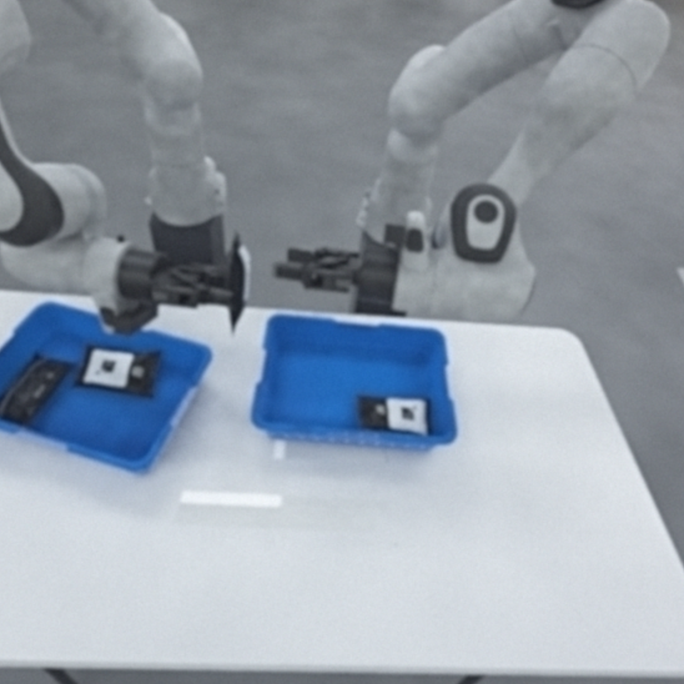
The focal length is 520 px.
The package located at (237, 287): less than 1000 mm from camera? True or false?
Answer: true
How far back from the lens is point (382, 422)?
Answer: 864 mm
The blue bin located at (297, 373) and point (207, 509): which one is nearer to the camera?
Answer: point (207, 509)
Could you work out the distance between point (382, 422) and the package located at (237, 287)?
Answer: 333 mm
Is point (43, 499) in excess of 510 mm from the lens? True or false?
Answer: true
